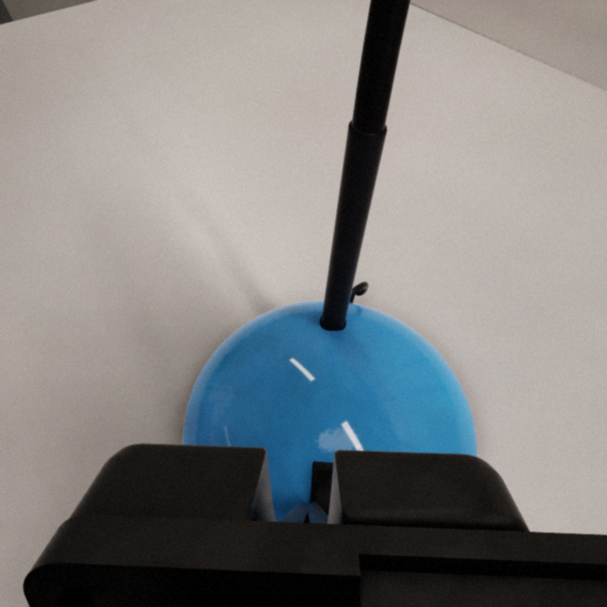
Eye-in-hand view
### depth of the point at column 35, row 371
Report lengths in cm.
approx. 23.4cm

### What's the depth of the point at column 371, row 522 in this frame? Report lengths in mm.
approx. 42mm

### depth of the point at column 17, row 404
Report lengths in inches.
approx. 8.8in

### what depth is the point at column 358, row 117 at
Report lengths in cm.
approx. 11.8cm

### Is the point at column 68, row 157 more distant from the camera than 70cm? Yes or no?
no

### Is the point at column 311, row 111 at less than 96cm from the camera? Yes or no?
yes

